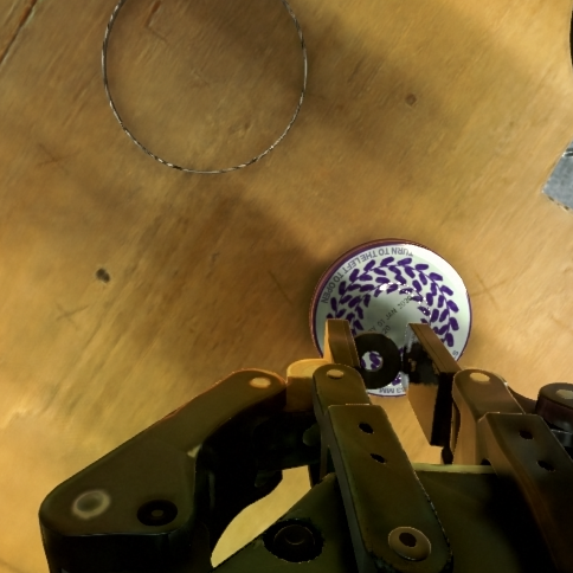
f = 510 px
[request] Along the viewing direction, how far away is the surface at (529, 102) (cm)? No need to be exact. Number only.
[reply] 20
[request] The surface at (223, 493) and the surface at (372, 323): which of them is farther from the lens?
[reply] surface at (372, 323)
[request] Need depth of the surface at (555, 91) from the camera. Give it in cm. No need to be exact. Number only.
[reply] 20
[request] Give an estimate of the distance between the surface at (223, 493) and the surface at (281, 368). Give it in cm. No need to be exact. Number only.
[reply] 12
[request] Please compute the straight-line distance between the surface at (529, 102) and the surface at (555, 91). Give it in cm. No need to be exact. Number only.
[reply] 1
